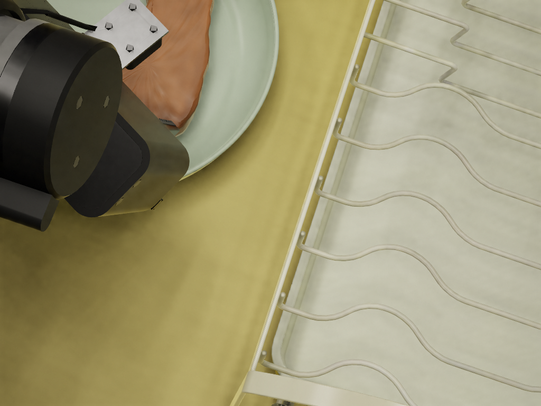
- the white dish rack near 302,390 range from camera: 61.6 cm.
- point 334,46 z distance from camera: 79.9 cm.
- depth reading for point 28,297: 72.5 cm.
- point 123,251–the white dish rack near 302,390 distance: 17.0 cm.
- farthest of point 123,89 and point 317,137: Point 317,137.
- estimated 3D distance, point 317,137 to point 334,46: 6.2 cm.
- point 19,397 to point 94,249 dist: 9.3 cm.
